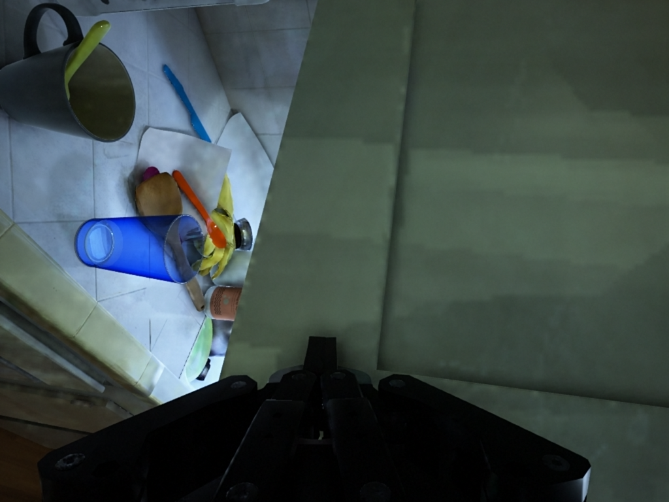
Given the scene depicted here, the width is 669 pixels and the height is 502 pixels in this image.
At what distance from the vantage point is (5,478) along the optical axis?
1.399m

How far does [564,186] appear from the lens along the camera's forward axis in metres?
0.211

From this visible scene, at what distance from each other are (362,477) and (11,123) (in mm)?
521

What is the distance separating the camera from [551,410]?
0.532 feet

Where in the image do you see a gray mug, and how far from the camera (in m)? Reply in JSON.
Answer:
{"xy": [44, 97], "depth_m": 0.389}

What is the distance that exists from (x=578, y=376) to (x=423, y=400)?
91 millimetres

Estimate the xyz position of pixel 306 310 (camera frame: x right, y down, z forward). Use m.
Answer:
(-0.014, 0.028, 0.200)

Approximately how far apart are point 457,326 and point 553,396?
45mm

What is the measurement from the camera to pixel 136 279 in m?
0.636

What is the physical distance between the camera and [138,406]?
2.756 feet

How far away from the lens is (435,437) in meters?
0.124

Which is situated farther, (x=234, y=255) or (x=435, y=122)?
(x=234, y=255)

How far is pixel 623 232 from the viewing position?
19.5 cm

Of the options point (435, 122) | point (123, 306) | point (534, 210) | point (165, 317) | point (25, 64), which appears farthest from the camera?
point (165, 317)

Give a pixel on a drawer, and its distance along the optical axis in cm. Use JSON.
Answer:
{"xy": [53, 357], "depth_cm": 62.2}

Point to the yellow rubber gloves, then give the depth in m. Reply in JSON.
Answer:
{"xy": [213, 255], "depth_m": 0.754}

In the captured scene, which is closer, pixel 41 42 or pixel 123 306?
pixel 41 42

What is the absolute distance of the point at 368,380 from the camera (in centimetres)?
14.6

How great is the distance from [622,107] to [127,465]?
0.891 feet

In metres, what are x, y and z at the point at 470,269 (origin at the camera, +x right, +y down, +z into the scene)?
(0.065, 0.009, 0.200)

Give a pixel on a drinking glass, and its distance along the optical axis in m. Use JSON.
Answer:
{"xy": [176, 259], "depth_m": 0.564}
